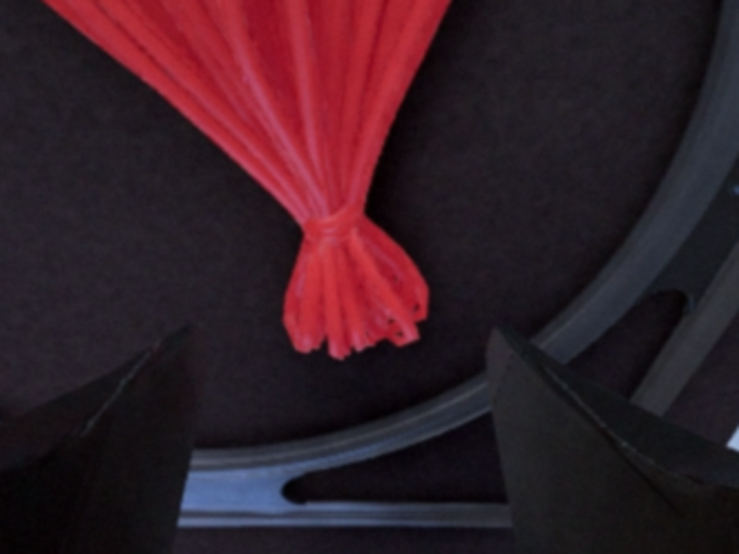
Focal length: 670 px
For the fingers to line up with the point at <389, 389>, the hand should shift 0.4 in right.
To center on the point at <440, 10>, the arm must translate right.
The gripper's remaining advance to be level with the point at <389, 389> is 0.9 in.
